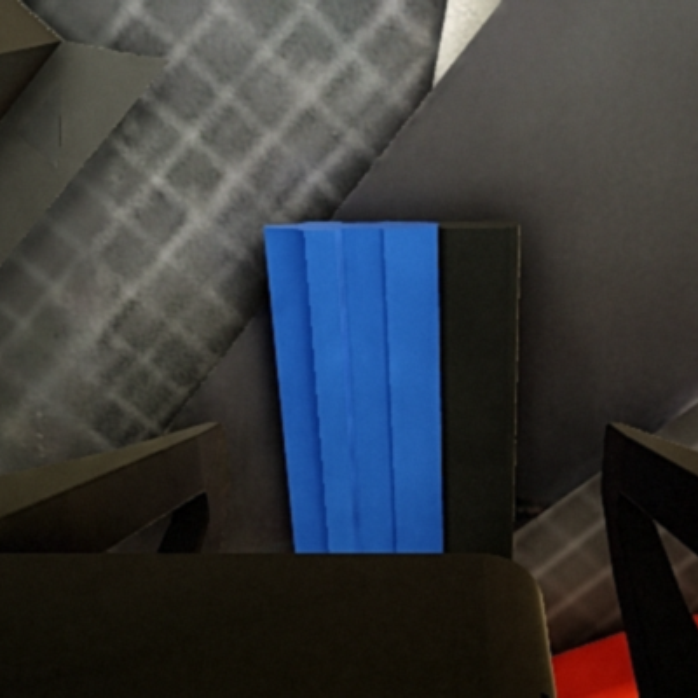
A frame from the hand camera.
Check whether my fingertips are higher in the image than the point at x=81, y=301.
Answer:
No
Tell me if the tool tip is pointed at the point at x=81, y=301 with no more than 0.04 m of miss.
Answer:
No
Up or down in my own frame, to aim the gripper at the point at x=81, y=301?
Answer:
Up
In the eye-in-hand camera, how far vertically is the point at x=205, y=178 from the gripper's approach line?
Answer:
Up by 0.047 m
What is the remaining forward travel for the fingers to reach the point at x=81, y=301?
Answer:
0.013 m
